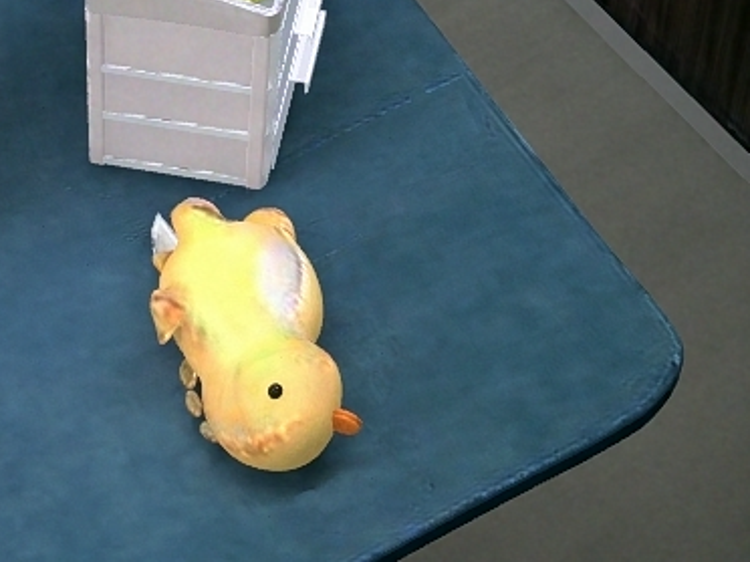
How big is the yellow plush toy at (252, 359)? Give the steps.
Real span ≈ 21.1 cm
Edges: (204, 199), (286, 469)
Span in the image = √((286 - 204)² + (469 - 199)²) = 282 px
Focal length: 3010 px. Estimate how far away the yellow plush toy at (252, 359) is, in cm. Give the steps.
Depth = focal length × real span / span in the image = 3010 × 21.1 / 282 = 225.2 cm
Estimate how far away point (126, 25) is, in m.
2.167
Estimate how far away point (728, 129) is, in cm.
313.0
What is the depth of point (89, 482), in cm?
217.5
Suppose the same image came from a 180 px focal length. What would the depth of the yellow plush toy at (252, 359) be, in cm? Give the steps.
Depth = focal length × real span / span in the image = 180 × 21.1 / 282 = 13.5 cm
